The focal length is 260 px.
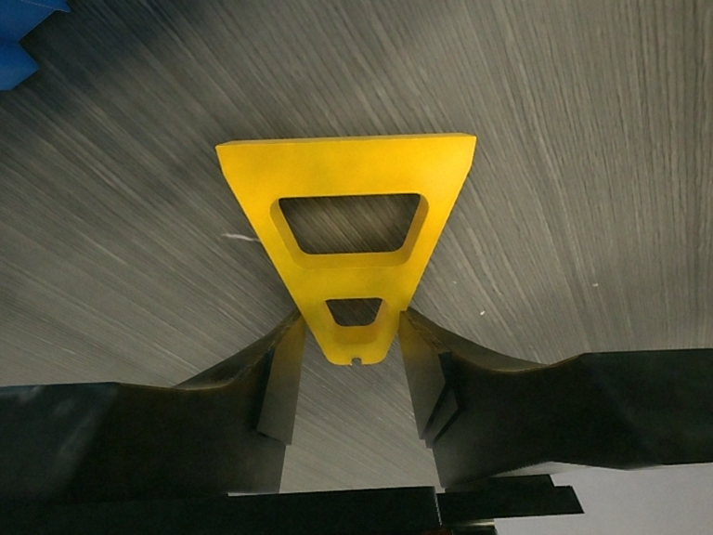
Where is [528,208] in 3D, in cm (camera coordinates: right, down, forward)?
(9.3, -3.2, 13.8)

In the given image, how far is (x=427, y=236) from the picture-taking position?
0.369 ft

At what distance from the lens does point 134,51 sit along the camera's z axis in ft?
0.323

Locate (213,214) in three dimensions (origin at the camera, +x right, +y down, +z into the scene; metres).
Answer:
(-0.075, -0.028, 0.133)

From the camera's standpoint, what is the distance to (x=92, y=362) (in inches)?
7.45

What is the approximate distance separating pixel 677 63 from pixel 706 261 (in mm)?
131

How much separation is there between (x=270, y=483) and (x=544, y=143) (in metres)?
0.183

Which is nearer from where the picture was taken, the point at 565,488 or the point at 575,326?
the point at 565,488

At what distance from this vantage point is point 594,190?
13.5 cm

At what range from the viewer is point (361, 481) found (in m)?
0.322

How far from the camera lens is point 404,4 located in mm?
94

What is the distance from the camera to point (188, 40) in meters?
0.097

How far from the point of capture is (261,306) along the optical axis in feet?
0.549

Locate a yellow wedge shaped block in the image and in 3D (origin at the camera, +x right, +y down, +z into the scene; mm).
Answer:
(358,170), at (1, -37, 97)

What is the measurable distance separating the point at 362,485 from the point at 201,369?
272mm

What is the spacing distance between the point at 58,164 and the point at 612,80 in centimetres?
24.9

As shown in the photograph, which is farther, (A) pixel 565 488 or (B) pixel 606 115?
(B) pixel 606 115

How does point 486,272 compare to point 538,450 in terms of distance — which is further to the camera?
point 486,272
